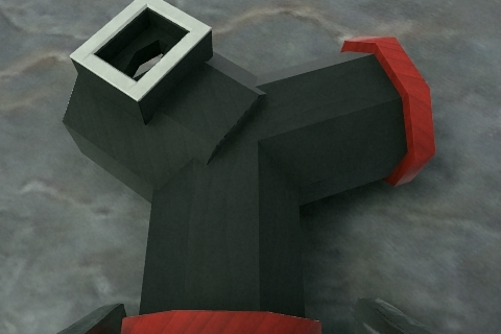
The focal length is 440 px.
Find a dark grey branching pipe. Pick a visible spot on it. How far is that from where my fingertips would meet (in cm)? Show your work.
Where the fingertips would meet: pixel (242, 295), depth ≈ 12.0 cm
Dark grey branching pipe: pixel (237, 140), depth ≈ 11.8 cm
Ahead = object depth - fingertip depth = 11.8 - 12.0 = -0.2 cm
Right of the fingertips ≈ -0.1 cm
Down from the fingertips ≈ -4.2 cm
Total distance = √(ahead² + right² + down²) = √((-0.2)² + (-0.1)² + (-4.2)²) = 4.2 cm
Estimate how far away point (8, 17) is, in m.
0.202
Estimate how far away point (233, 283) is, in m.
0.100
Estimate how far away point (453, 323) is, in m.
0.139
